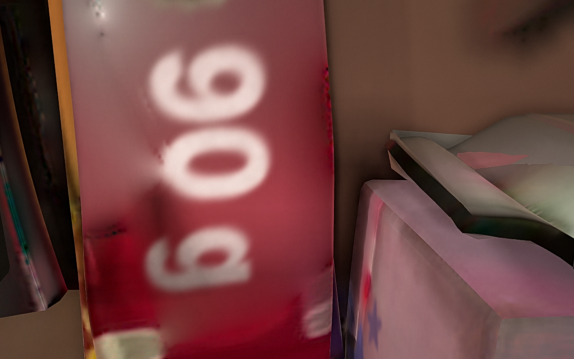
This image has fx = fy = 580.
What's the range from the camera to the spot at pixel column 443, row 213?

163 mm

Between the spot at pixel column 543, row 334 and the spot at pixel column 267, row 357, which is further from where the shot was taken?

the spot at pixel column 267, row 357

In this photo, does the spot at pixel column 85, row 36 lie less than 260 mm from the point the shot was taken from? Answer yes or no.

yes

